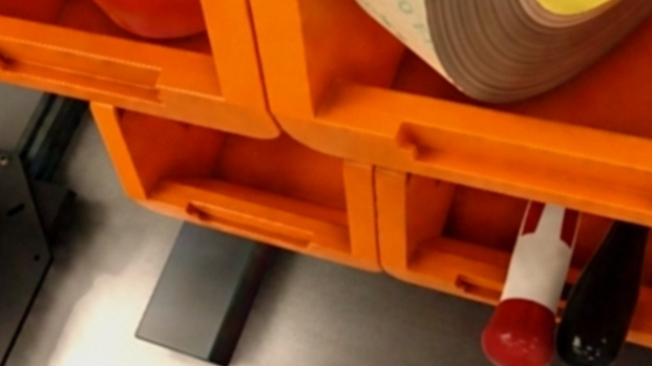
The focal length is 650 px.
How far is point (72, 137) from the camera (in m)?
0.47
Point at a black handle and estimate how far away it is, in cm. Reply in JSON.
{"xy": [609, 266], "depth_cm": 19.2}
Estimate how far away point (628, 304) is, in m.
0.19
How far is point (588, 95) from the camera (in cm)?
15.3
